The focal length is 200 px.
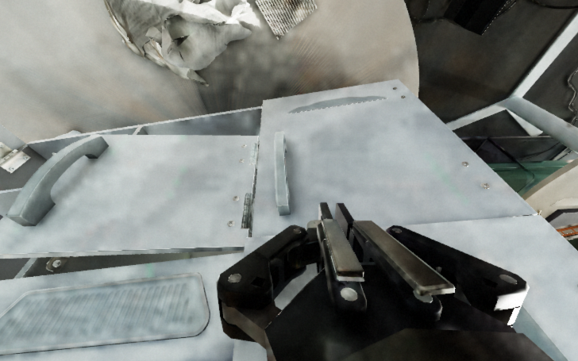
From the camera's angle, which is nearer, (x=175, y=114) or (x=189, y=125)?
(x=189, y=125)

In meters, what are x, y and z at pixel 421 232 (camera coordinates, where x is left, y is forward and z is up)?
(-0.109, 0.164, -0.043)

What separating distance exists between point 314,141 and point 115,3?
33.2 cm

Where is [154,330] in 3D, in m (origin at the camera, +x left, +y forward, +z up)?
(0.100, 0.153, -0.113)

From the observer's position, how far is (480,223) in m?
0.17

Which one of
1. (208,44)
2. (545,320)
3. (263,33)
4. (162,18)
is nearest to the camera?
(545,320)

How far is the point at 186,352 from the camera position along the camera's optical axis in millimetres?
142

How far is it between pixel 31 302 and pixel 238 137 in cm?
26.1

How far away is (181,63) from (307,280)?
1.178 feet

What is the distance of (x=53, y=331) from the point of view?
164 millimetres

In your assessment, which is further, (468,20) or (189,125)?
(468,20)

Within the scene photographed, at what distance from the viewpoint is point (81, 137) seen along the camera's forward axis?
1.373ft

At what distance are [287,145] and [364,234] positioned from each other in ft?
0.66

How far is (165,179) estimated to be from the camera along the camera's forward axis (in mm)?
245

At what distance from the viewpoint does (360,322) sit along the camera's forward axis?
0.223ft

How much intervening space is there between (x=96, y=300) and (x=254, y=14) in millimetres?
431

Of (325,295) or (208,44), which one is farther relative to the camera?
(208,44)

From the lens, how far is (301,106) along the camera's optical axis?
35.2cm

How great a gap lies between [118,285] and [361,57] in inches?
19.51

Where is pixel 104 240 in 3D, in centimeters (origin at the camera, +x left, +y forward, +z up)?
(16.9, 19.0, -5.6)

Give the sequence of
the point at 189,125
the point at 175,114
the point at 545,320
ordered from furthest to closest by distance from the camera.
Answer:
the point at 175,114 → the point at 189,125 → the point at 545,320

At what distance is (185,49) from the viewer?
31.9 cm

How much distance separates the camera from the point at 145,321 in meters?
0.16
